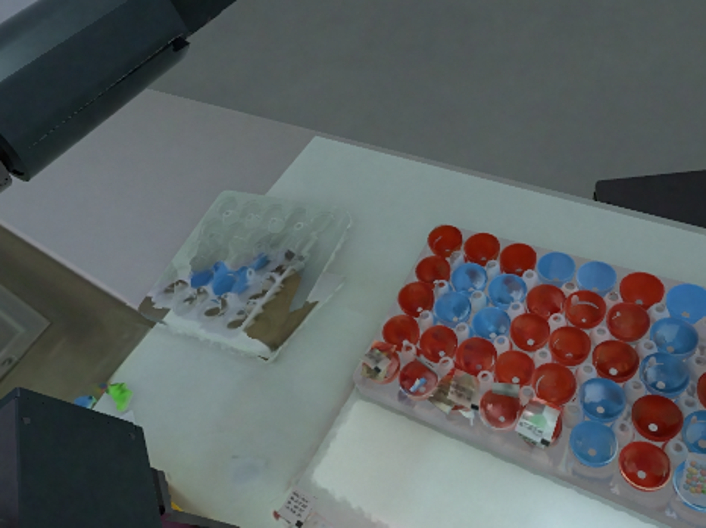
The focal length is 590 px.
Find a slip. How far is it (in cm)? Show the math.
Position in the image: (535, 424)
Opposite edges: (531, 438), (547, 405)
Apparent size = √((547 − 531)² + (438 − 405)²) = 37 px
True size ≈ 2.6 cm
Depth = focal length × true size ÷ apparent size = 590 × 2.6 ÷ 37 = 41.5 cm
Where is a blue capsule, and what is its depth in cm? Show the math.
Position in the image: (591, 436)
Opposite edges: (593, 420), (593, 467)
Apparent size = 467 − 420 = 47 px
True size ≈ 3.1 cm
Depth = focal length × true size ÷ apparent size = 590 × 3.1 ÷ 47 = 38.9 cm
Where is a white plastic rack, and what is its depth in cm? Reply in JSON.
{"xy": [226, 280], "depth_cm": 58.9}
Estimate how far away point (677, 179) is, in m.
1.08
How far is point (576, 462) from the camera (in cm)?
38.7
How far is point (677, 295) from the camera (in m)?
0.44
